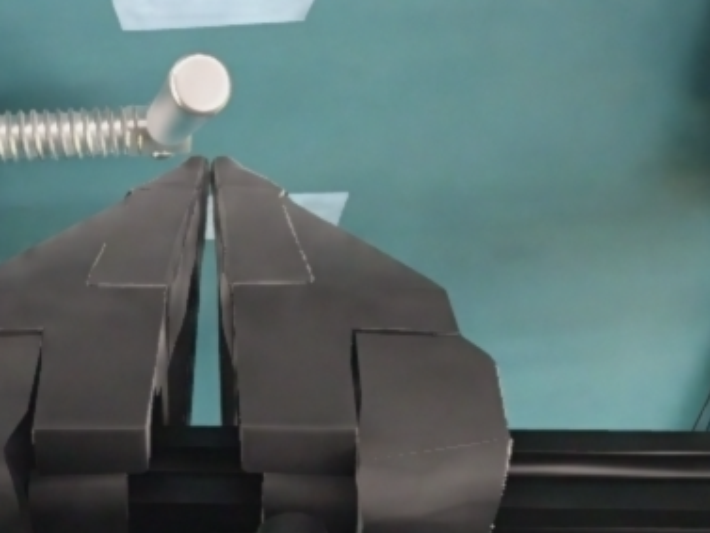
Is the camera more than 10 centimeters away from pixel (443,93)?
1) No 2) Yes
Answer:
2
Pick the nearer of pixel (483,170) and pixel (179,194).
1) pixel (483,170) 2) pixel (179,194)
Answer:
2
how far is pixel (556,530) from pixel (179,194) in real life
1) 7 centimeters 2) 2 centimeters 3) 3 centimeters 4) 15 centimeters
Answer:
1
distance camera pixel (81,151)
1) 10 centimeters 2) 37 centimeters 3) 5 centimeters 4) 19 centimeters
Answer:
4
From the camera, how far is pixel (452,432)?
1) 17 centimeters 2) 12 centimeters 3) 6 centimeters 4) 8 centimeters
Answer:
4
